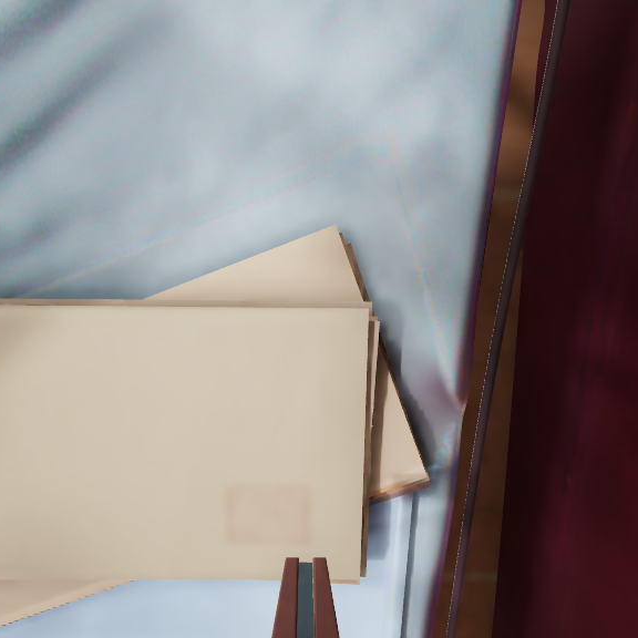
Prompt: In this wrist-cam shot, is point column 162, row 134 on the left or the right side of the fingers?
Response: Left

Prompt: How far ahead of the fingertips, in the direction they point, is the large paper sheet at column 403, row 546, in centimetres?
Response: About 7.2 cm

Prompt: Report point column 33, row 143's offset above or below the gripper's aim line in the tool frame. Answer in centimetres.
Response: Up: 15.2 cm

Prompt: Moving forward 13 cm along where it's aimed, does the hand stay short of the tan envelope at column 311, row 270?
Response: No

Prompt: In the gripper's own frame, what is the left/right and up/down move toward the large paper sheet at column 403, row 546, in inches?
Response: Right: 1.9 in / down: 1.4 in

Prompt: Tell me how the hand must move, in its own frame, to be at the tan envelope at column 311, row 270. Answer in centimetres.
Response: Right: 0.2 cm / up: 9.9 cm / forward: 6.0 cm

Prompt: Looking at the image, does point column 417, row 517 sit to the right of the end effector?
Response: Yes

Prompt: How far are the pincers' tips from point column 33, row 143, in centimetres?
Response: About 20.1 cm

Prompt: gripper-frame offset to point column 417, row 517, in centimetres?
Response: Right: 5.6 cm / down: 2.5 cm / forward: 7.8 cm

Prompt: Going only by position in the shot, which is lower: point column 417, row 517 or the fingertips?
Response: The fingertips

